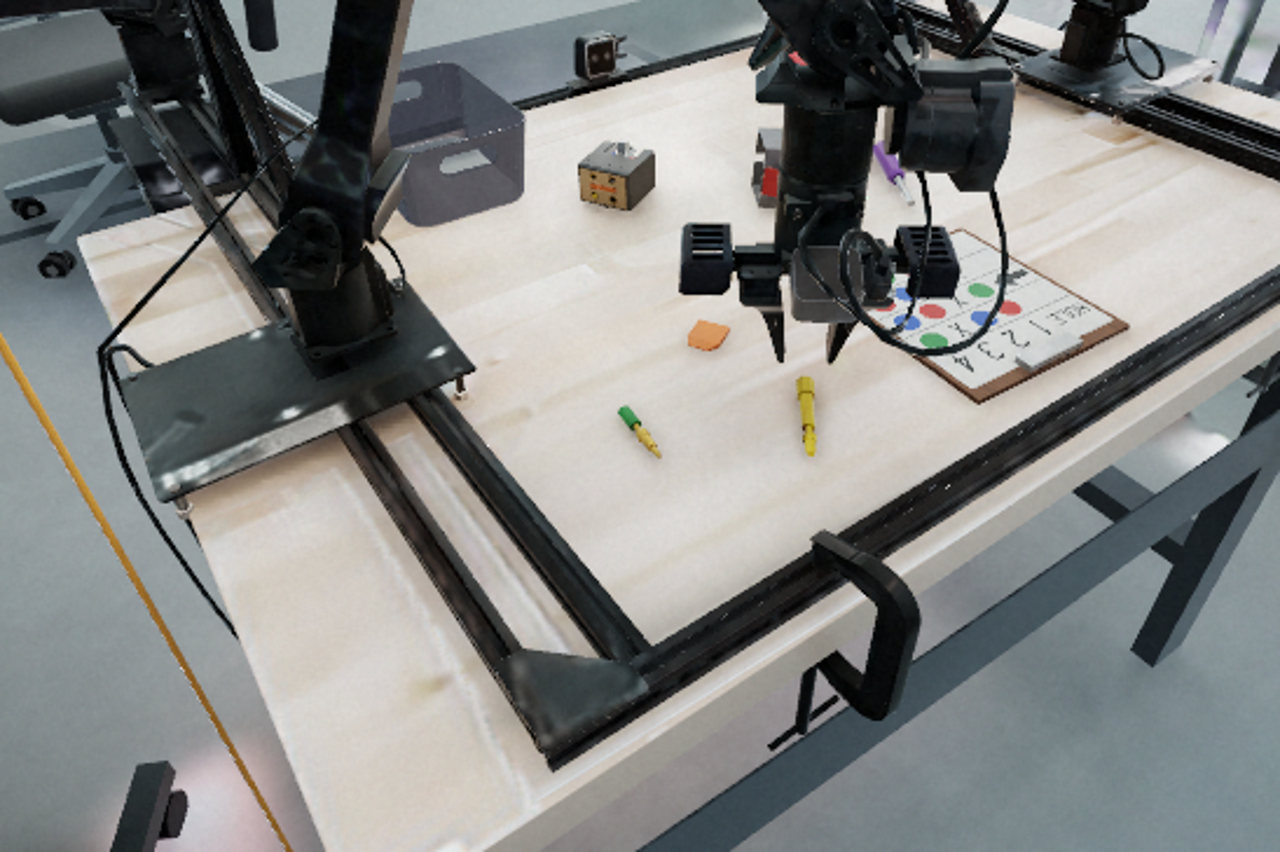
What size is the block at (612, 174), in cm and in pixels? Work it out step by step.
Physical size ≈ 7.6 cm
Opposite edges: (578, 174), (654, 174)
Size in pixels = 654 − 578 = 76 px
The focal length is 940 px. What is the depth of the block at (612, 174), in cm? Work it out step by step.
Depth = focal length × physical size ÷ size in pixels = 940 × 7.6 ÷ 76 = 94.0 cm
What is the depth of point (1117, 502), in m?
1.41
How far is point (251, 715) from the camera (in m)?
1.41
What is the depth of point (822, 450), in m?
0.66
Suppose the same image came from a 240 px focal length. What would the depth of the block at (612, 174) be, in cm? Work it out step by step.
Depth = focal length × physical size ÷ size in pixels = 240 × 7.6 ÷ 76 = 24.0 cm
